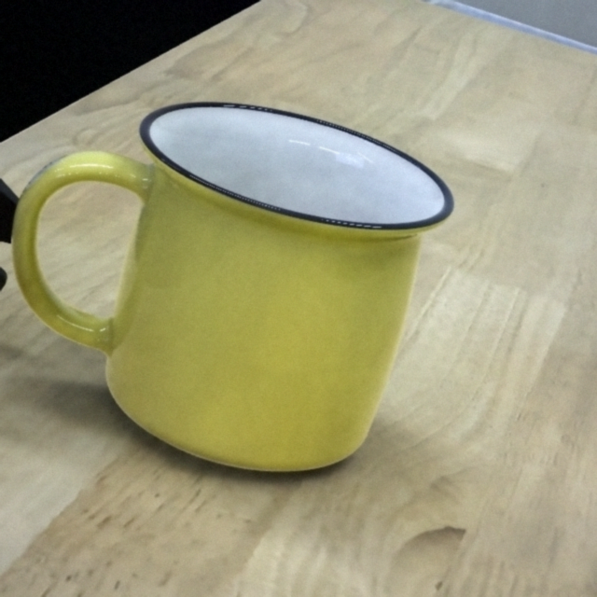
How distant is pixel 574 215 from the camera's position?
866 mm

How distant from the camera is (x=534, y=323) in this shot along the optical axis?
0.72m

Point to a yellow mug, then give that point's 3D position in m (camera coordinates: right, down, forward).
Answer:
[277, 340], at (-0.006, 0.012, 0.528)

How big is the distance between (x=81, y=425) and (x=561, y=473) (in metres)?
0.16

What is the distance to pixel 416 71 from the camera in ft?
3.41

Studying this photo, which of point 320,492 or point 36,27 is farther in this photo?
point 36,27

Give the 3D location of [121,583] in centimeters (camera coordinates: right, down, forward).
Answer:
(-4.6, 7.4, 48.0)

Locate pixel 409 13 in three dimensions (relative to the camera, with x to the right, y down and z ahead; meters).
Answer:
(0.069, -0.179, 1.168)

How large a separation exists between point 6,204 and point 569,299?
27.1 centimetres

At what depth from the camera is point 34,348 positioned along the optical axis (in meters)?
0.59

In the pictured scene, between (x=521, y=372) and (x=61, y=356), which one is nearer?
(x=61, y=356)

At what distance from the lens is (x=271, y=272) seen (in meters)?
0.52

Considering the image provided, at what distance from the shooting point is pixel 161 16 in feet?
6.47

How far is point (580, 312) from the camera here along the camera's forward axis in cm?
74.8

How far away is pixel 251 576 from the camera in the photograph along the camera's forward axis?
0.50 metres

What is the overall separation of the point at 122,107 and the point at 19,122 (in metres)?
1.26

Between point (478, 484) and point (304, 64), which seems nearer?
point (478, 484)

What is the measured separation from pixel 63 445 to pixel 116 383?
2.9cm
